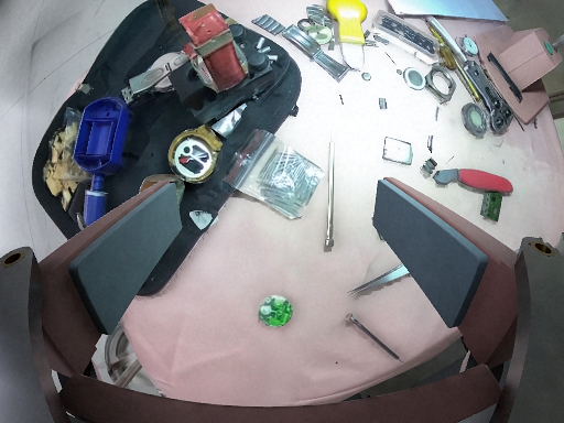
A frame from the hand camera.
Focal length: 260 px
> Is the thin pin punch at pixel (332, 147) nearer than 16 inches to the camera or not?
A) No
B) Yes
B
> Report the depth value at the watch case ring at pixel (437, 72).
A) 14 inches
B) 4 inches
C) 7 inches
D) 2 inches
C
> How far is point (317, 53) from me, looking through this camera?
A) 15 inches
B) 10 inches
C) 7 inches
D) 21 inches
C
